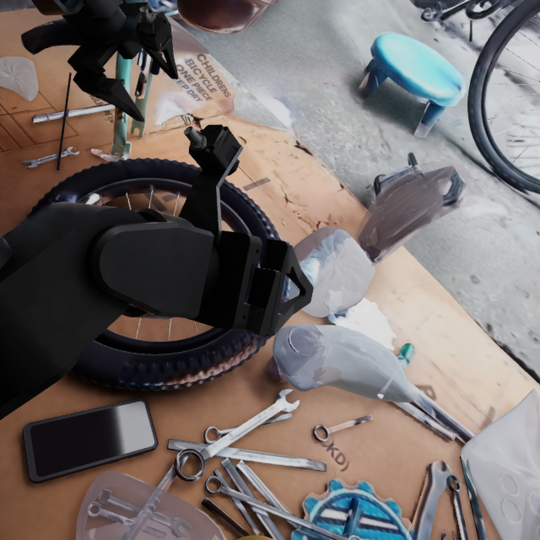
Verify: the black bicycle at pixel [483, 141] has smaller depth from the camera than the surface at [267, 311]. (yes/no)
no

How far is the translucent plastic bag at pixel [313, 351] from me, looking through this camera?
749 millimetres, roughly.

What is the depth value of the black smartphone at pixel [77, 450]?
It's 627 millimetres away.

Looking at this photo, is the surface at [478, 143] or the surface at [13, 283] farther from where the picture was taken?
I'd go with the surface at [478, 143].

